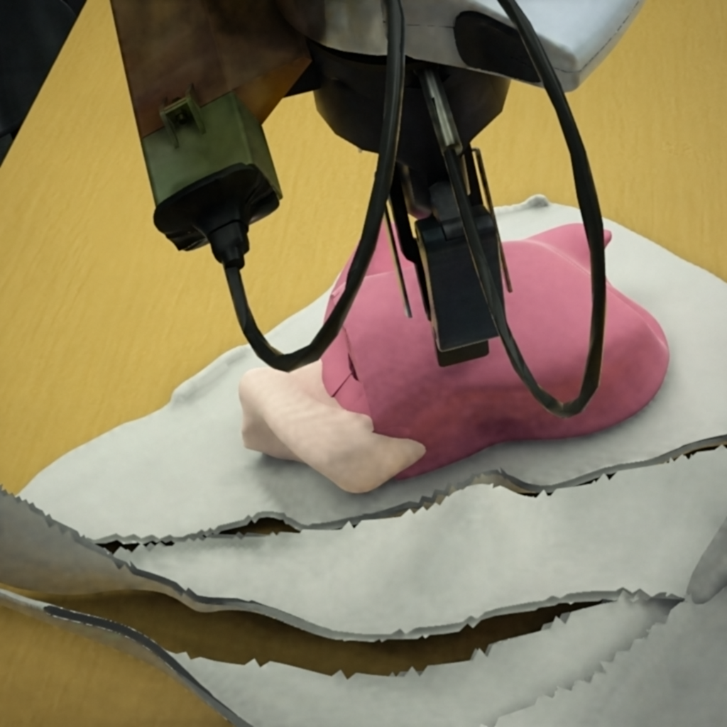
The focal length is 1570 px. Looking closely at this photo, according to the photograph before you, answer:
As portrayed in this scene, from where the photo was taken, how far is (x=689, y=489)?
2.091 feet

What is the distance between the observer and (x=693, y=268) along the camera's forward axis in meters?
0.80

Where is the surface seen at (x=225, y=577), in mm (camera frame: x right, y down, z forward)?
(-59, 91, 668)

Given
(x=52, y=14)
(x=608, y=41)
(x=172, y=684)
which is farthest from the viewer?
(x=52, y=14)

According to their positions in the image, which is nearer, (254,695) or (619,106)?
(254,695)

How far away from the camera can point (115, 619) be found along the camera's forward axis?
69.4 cm

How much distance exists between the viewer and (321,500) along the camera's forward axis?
72.1 cm

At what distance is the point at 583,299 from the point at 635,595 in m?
0.14

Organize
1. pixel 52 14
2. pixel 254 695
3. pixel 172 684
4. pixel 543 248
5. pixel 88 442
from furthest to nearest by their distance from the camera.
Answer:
pixel 52 14 > pixel 88 442 > pixel 543 248 > pixel 172 684 > pixel 254 695

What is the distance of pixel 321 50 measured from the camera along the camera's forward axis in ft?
1.78

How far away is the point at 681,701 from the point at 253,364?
0.33 metres

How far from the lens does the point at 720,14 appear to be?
99.7 centimetres

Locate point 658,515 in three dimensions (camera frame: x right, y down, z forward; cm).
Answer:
(12.0, 6.2, 63.7)

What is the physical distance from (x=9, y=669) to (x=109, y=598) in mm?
53

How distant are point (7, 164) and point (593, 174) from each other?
0.38 meters

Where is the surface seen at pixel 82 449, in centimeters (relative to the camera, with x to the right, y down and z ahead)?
(-14.0, 4.3, 78.1)

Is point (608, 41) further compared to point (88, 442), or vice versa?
point (88, 442)

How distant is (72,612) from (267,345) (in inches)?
5.96

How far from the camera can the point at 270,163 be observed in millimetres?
515

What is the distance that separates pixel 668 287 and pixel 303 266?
202mm

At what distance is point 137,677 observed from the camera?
66.6cm

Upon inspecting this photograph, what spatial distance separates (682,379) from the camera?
0.74 metres

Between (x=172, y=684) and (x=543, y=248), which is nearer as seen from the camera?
(x=172, y=684)
